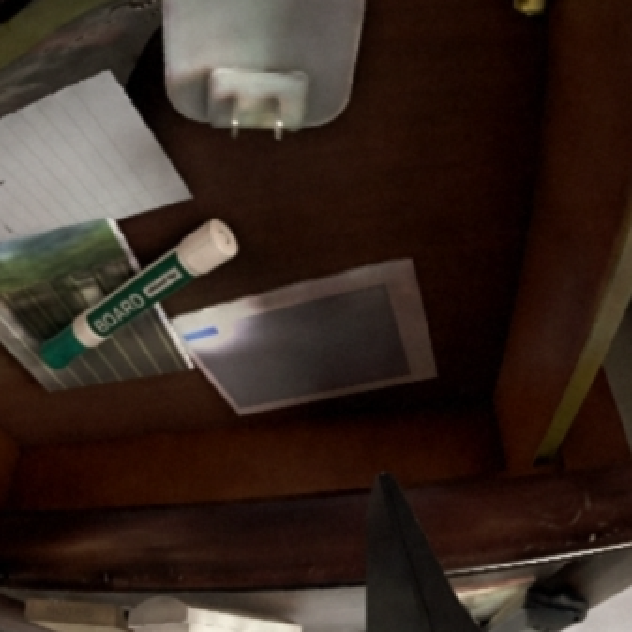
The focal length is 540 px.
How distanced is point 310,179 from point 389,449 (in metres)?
0.188

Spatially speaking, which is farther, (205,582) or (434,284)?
(434,284)

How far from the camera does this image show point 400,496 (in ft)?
0.287

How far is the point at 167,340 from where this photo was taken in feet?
0.902

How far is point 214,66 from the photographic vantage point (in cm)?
15.6

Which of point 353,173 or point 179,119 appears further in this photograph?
point 353,173

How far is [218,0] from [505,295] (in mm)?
195

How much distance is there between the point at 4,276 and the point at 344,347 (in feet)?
0.584

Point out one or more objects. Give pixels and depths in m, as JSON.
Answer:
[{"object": "white charger", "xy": [237, 14], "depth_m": 0.143}, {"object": "white box", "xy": [195, 629], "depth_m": 0.301}, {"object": "grey paper", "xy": [374, 338], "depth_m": 0.288}, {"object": "green grey sheet", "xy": [51, 269], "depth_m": 0.228}, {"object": "green white marker", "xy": [162, 276], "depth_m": 0.223}]

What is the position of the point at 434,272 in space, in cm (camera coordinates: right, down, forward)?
(5.6, -2.1, 25.6)

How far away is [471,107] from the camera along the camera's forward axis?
190 mm

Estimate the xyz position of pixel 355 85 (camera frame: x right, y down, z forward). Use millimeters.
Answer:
(16, -82, 182)

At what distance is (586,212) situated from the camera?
0.171 metres

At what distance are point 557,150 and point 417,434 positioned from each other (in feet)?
0.676

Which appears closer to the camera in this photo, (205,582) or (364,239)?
(205,582)

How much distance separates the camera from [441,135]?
0.654ft

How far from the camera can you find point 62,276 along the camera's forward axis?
0.762ft

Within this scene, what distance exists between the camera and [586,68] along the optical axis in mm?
146
